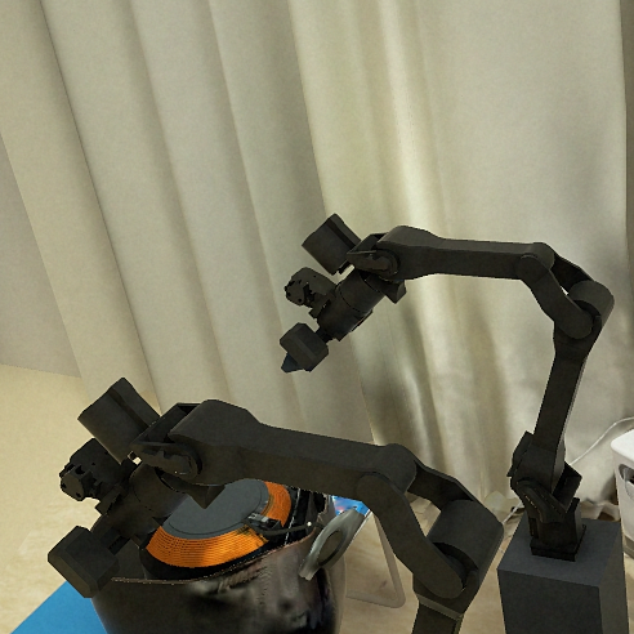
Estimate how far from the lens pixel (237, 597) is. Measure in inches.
43.4
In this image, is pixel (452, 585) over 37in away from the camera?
no
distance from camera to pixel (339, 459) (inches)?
30.1
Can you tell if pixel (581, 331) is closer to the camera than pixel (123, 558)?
yes
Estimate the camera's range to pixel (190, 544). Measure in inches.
44.8
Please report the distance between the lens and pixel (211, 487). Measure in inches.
34.2
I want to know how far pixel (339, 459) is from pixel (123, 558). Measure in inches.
24.6
